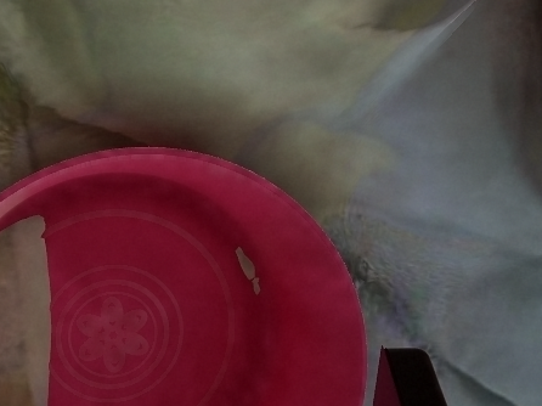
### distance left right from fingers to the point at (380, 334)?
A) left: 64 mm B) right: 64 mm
B)

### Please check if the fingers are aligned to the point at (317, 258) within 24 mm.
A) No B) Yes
A)

